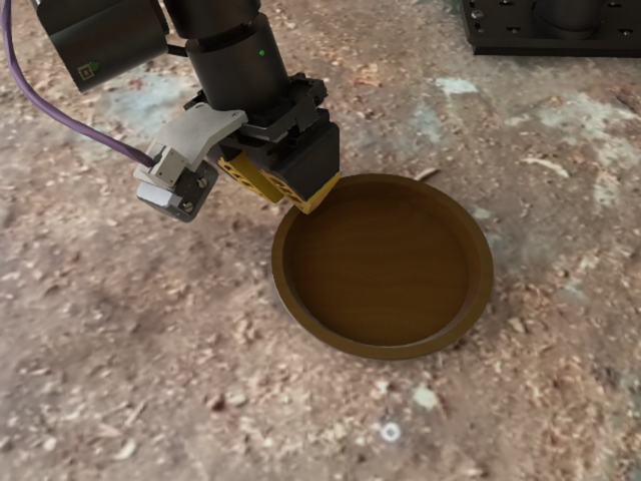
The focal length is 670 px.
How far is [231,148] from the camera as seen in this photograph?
479mm

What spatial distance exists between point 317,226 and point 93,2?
22.9cm

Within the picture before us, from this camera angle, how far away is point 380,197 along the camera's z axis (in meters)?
0.533

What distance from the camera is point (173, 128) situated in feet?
1.437

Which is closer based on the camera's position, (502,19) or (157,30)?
(157,30)

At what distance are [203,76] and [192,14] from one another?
0.142ft

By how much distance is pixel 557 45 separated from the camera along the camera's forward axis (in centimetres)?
64.4

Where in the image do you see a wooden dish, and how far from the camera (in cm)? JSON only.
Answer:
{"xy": [403, 302], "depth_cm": 48.0}

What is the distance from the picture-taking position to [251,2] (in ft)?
1.328

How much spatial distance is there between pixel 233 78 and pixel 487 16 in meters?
0.344

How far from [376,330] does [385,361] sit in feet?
0.096

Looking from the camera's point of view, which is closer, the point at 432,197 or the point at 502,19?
the point at 432,197

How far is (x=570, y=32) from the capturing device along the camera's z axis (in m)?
0.633

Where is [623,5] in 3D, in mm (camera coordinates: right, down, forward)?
(307, -238, 674)

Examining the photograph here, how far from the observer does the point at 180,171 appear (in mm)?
397

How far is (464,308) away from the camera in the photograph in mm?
472

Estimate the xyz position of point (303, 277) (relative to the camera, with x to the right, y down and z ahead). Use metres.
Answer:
(-0.012, 0.027, 0.488)

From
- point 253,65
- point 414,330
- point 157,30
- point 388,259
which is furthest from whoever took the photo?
point 388,259
